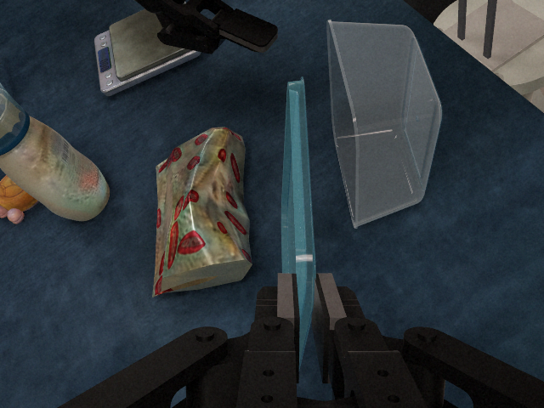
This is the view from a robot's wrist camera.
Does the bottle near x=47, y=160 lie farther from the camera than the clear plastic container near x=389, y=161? Yes
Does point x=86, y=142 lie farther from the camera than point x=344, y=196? Yes
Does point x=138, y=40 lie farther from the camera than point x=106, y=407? Yes
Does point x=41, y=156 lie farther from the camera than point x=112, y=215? No
